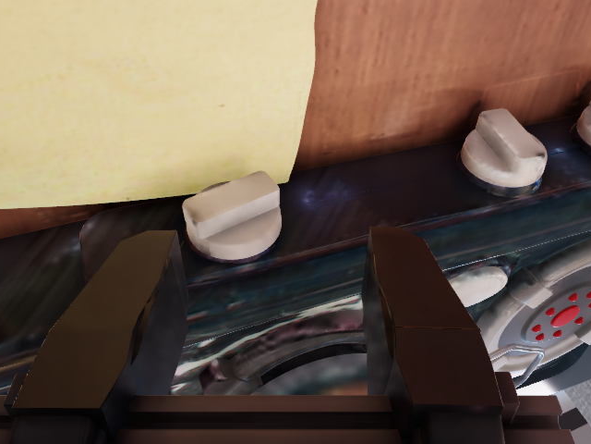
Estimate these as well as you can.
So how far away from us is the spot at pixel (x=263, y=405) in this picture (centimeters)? 9.5 centimeters
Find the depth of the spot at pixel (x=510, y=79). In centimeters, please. 19.5 centimeters
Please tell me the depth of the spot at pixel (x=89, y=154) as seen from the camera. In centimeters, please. 14.6 centimeters
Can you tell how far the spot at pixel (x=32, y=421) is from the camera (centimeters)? 8.6 centimeters
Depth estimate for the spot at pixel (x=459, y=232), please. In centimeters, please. 17.5 centimeters
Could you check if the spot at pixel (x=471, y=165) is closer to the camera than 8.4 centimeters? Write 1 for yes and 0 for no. 0
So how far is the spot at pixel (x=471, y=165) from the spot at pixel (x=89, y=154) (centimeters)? 11.4 centimeters
